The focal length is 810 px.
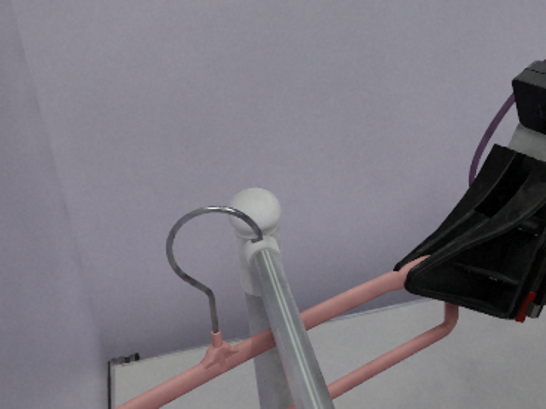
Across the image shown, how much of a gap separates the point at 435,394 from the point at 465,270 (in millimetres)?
632

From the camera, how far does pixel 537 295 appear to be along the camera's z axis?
1.709 ft

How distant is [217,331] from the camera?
0.408 meters

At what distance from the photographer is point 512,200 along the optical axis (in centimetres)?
49.9

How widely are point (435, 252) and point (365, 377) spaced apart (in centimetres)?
8.7

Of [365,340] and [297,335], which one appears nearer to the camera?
[297,335]

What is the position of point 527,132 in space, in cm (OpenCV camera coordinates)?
(17.4, -4.9, 54.5)

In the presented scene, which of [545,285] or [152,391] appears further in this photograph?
[545,285]

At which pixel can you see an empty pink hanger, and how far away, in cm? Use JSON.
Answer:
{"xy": [239, 353], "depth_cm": 42.2}

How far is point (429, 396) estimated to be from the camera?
1084 mm

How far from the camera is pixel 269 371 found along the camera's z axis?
1.697 ft

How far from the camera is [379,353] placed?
1.176 m

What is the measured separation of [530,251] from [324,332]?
75.7 centimetres

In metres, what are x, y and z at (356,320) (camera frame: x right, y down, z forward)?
(0.130, 0.180, 1.251)

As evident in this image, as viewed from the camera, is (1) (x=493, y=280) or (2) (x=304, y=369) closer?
(2) (x=304, y=369)

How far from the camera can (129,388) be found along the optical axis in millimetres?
1181

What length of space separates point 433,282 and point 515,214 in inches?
2.60

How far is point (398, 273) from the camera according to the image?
0.476 metres
